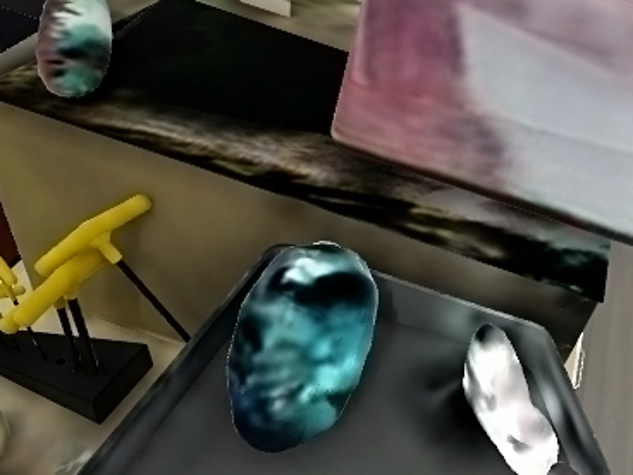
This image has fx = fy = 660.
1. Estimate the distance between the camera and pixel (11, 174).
33.8 inches
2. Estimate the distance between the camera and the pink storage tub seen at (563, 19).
22.1 inches
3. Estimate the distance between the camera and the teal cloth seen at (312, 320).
21.6 inches
